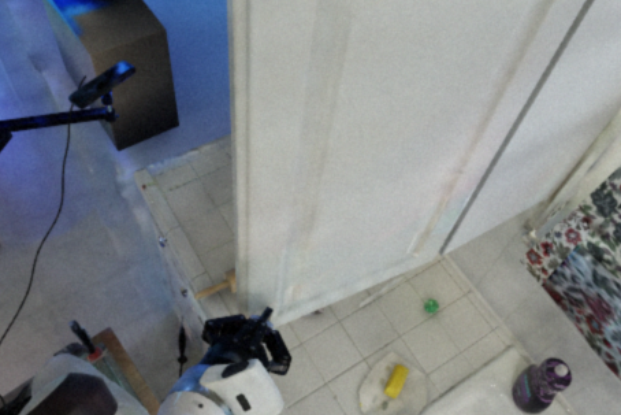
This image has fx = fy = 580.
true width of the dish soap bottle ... 0.09 m
